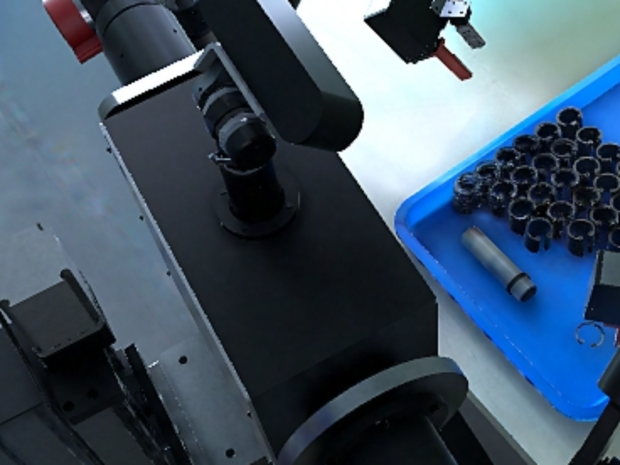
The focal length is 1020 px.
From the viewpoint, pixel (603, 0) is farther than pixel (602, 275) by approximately 49.0cm.
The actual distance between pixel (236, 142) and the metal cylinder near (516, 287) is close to 69.5cm.
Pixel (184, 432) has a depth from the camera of 103.2cm.
